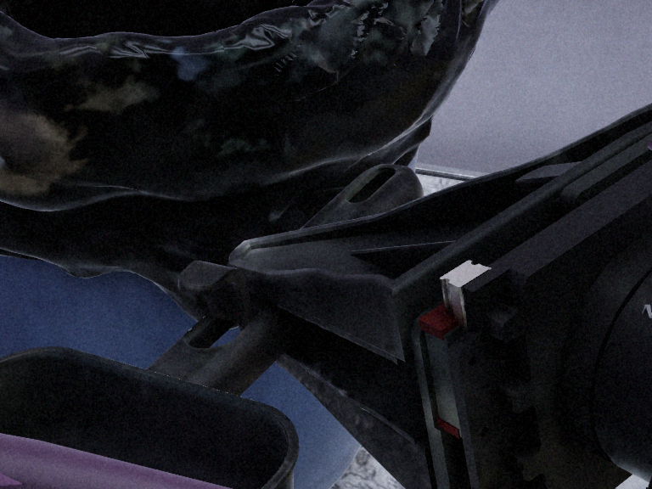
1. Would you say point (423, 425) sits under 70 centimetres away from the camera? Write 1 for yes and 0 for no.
1
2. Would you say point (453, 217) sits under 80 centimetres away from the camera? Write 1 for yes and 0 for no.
1
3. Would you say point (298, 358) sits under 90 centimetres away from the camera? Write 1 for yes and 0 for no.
1
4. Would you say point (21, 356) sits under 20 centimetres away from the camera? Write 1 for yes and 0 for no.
0
